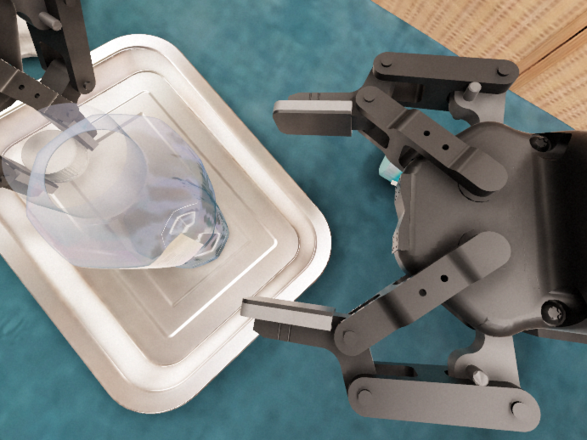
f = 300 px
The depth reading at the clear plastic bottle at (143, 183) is 9.0 cm.
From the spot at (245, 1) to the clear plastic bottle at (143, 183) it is 28.9 cm.
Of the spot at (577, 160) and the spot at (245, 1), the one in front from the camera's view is the spot at (577, 160).
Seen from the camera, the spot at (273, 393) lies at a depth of 24.2 cm.
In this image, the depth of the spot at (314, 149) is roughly 27.5 cm.
